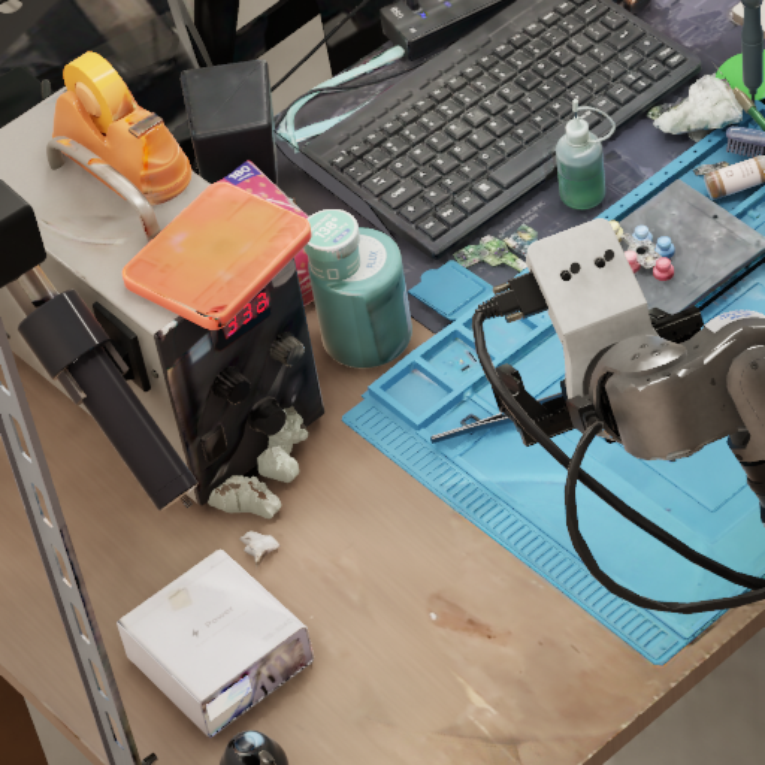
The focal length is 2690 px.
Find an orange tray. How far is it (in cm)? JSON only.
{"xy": [215, 271], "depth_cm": 164.4}
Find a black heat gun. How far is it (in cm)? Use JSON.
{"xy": [166, 483], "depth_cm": 163.5}
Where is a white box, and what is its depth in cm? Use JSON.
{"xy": [214, 653], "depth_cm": 162.5}
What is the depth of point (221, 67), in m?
1.900
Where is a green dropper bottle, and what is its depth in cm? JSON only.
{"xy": [584, 180], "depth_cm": 187.2}
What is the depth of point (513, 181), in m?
1.905
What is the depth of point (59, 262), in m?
1.683
